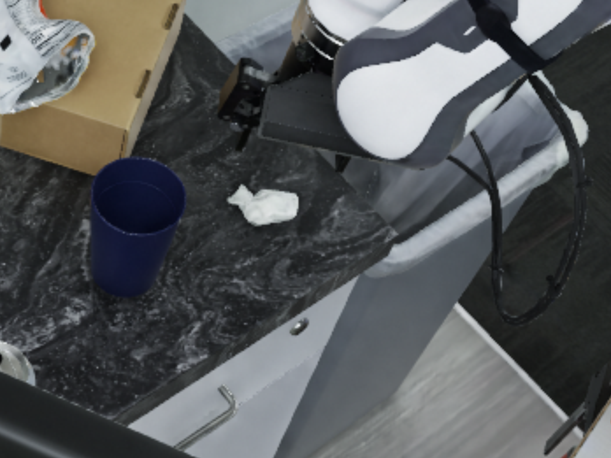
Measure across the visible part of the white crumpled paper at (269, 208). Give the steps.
True span: about 6.5 cm
Edges: (230, 202), (296, 213)
Span in the image = sqrt((296 - 230)^2 + (213 - 202)^2) = 67 px
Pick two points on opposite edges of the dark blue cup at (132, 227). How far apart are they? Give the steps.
True span: about 7.7 cm
Edges: (89, 227), (177, 227)
Span in the image = 177 - 89 = 88 px
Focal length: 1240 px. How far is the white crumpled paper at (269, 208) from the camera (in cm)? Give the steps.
Depth = focal length * true span / span in the image = 1240 * 6.5 / 67 = 120.3 cm
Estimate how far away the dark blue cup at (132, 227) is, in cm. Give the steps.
Depth = focal length * true span / span in the image = 1240 * 7.7 / 88 = 108.5 cm
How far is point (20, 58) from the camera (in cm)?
114.7
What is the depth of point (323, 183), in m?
1.24
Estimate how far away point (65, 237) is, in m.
1.15
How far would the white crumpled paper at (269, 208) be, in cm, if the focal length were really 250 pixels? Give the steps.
Depth = focal length * true span / span in the image = 250 * 6.5 / 67 = 24.3 cm
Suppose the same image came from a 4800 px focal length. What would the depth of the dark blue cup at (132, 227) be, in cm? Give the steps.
Depth = focal length * true span / span in the image = 4800 * 7.7 / 88 = 420.0 cm
